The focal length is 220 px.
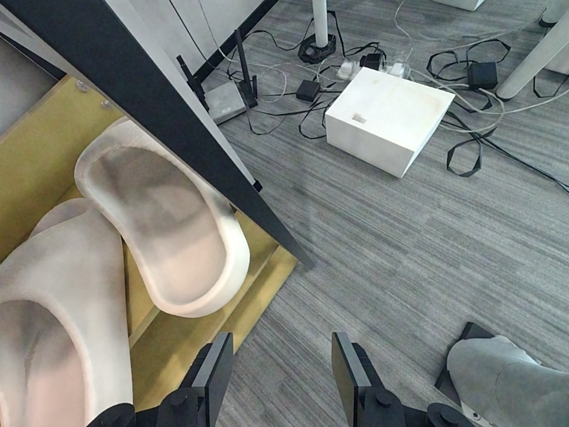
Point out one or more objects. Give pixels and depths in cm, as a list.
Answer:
- power brick (479,72): 74.0 cm
- router (218,104): 95.4 cm
- white box (368,129): 62.4 cm

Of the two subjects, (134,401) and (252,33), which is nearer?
(134,401)

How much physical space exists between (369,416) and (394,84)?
31.25 inches

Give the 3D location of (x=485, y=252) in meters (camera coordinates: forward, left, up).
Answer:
(0.582, -0.527, -0.101)

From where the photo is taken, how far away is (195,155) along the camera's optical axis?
134 mm

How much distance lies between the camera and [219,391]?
96 mm

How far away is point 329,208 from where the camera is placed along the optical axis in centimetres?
71.7

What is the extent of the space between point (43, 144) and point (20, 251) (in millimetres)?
149

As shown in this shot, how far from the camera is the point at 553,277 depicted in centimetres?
53.4

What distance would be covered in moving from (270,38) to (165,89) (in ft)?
4.173

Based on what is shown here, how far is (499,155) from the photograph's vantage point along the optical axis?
660mm

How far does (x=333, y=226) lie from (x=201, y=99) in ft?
2.438

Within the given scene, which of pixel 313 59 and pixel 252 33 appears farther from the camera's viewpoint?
pixel 252 33

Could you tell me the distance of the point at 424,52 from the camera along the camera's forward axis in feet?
2.799

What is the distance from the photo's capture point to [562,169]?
61.0 cm

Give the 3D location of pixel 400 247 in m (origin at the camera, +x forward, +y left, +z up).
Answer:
(0.631, -0.328, -0.097)

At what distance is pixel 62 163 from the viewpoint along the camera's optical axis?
0.960 ft

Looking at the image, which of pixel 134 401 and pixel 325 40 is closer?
pixel 134 401
